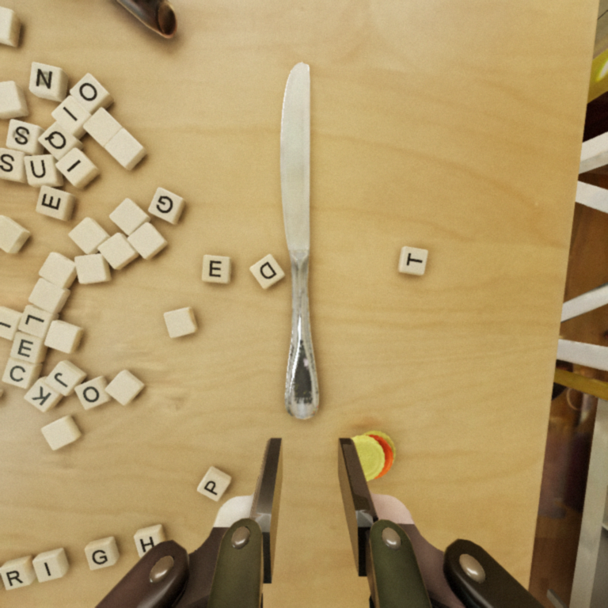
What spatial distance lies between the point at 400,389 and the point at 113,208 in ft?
0.827

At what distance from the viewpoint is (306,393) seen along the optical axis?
14.5cm

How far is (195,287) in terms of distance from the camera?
0.146 metres

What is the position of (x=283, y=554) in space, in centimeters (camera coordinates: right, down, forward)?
(-1.7, 20.3, 16.0)

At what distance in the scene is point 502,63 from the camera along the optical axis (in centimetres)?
14.6

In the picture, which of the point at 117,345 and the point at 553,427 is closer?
the point at 117,345

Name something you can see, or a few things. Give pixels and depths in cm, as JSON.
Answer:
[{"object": "silver table knife", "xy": [292, 120], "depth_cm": 14.0}]

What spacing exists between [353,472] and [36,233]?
0.247 m

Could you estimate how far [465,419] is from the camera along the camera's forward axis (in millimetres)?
160

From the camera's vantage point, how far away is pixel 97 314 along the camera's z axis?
0.473 ft

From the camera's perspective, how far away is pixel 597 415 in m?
0.899

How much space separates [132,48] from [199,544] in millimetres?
368

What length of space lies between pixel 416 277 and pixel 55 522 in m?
0.334

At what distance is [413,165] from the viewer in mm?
147

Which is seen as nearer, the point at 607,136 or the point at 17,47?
the point at 17,47

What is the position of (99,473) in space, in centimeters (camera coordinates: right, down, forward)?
(-15.6, 12.9, 15.0)

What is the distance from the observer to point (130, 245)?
0.139 m

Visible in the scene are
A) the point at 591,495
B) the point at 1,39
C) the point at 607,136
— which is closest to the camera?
the point at 1,39
